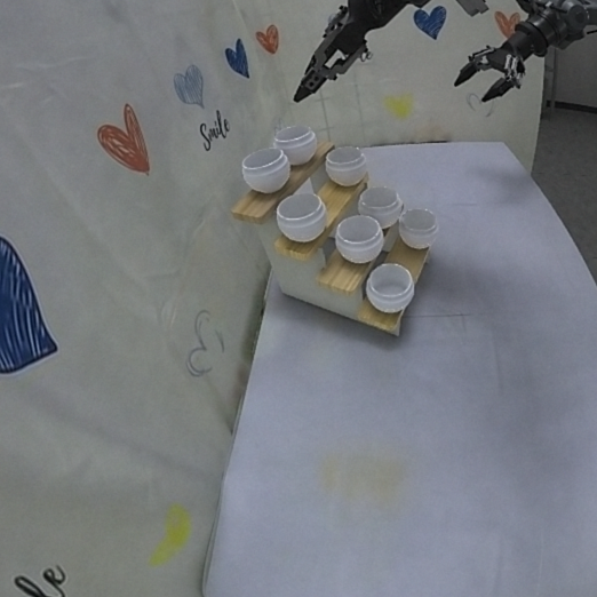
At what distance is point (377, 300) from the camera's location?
0.375 m

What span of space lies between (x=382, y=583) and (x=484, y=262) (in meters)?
0.488

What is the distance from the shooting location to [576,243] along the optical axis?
1.264m

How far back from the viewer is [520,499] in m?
0.261

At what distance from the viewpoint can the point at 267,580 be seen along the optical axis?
0.271m

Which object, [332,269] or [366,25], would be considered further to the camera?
[332,269]

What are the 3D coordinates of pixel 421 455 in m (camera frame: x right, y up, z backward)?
(0.150, -0.187, -0.333)

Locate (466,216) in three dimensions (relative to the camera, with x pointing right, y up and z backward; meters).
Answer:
(0.327, 0.155, -0.548)

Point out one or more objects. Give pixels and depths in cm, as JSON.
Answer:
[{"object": "white pot", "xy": [299, 145], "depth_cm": 38.7}]

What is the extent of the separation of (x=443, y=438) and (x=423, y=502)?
81 millimetres

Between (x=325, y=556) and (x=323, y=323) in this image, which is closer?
(x=325, y=556)

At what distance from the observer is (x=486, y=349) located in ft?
1.280

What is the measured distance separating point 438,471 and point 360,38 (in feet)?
1.549

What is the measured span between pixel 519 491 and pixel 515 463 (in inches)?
1.41

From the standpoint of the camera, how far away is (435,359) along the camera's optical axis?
40.3cm

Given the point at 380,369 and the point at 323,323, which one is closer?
the point at 380,369

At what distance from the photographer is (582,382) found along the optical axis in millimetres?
313

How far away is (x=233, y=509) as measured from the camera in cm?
33.6
